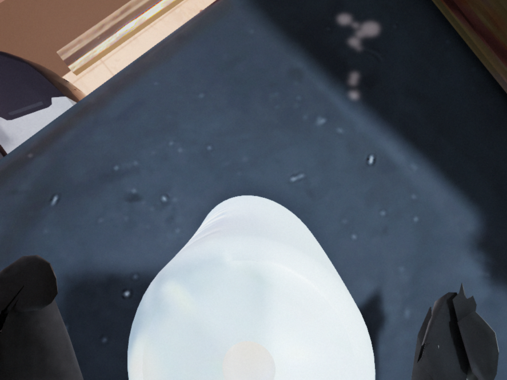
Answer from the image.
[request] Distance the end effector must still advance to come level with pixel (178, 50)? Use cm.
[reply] I'd say 11.7 cm.
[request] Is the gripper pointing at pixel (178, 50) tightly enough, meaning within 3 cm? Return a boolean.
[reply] false
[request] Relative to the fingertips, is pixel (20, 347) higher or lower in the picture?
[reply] Pixel (20, 347) is lower in the picture.
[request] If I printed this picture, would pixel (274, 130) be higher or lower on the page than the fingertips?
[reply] Pixel (274, 130) is higher in the picture.
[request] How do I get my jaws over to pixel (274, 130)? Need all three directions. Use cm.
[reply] I'd say 0.3 cm right, 0.6 cm up and 9.0 cm forward.
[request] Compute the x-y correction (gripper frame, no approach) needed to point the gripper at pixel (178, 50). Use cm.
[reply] To line the gripper up with pixel (178, 50) in its own frame, it should move 4.3 cm left and 3.5 cm up.
